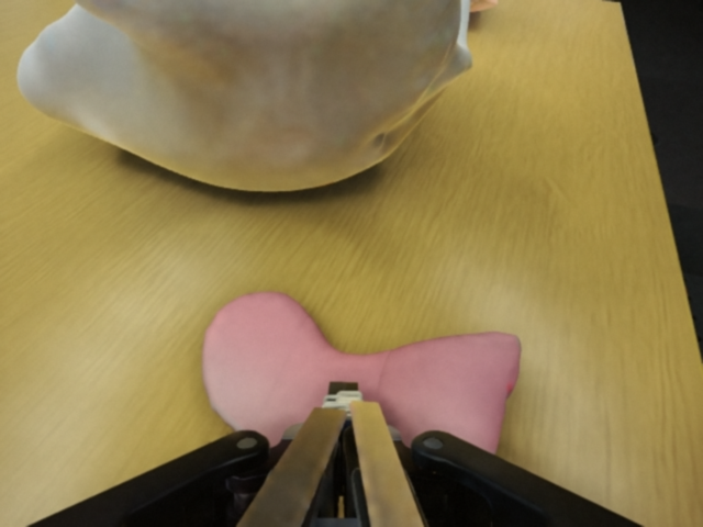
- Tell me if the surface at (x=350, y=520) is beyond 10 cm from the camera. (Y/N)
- N.
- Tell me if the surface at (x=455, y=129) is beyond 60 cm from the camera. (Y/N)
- N.
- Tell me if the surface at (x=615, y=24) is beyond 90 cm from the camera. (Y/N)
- N.
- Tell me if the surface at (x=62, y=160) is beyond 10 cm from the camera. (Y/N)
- Y.
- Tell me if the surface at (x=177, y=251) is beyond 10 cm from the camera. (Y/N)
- Y.
